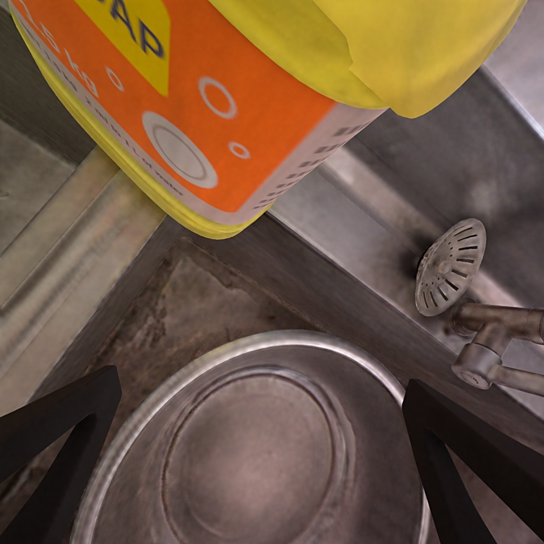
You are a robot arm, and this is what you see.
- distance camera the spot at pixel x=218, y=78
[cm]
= 6.2
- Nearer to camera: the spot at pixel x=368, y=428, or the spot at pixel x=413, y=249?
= spot at pixel x=413, y=249
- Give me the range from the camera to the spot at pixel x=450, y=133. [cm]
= 19.1
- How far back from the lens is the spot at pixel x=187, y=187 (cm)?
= 12.5
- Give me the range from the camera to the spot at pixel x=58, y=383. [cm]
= 22.2
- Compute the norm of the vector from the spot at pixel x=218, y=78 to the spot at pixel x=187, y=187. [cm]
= 6.8
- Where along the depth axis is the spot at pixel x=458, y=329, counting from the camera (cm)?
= 25.4
